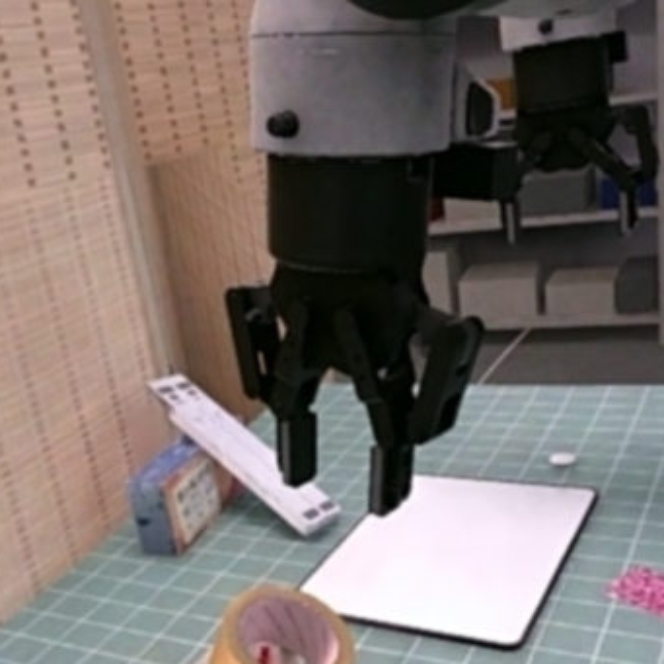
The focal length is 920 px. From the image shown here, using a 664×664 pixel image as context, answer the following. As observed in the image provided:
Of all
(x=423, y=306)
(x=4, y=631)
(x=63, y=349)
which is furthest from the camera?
(x=63, y=349)

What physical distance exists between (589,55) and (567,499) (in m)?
0.448

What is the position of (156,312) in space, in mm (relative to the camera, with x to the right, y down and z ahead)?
(-224, -23, 1170)

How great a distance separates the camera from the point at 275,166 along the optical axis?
409mm

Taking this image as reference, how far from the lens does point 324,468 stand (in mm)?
1149

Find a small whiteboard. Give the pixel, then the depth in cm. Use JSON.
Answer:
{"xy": [374, 577], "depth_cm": 86.6}

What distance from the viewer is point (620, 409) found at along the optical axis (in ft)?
3.979

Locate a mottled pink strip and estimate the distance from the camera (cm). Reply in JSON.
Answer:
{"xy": [655, 594], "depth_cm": 79.6}

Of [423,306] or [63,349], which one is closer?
[423,306]

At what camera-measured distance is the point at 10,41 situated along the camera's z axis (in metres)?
0.955

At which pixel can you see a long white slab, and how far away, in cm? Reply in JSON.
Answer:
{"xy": [304, 503], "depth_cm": 98.2}

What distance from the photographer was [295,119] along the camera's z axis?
1.261ft

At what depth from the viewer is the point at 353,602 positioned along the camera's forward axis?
827mm

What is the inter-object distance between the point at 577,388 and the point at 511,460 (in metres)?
0.253

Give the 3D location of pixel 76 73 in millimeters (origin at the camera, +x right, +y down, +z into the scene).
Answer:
(-288, -289, 1050)

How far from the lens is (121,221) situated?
1.116m

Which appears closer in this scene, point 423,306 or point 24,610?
point 423,306

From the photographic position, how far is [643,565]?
2.771 ft

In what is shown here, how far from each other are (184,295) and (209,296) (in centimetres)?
6.2

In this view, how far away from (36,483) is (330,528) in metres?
0.321
